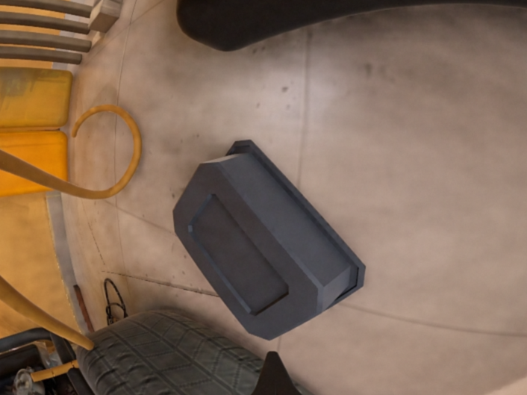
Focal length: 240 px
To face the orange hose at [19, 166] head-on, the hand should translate 8.2 inches to the left and 3.9 inches up.
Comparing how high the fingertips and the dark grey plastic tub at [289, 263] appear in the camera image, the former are lower.
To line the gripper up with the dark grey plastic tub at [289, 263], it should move 0.6 inches to the right and 0.8 inches up.
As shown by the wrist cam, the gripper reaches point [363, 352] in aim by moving down.
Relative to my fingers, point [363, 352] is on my right.
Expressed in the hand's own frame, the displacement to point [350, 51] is 2.8 inches to the right, 7.4 inches up and 4.3 inches forward.
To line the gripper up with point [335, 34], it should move 2.4 inches to the right and 8.2 inches up.
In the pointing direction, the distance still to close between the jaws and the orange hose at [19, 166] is 1.7 inches.
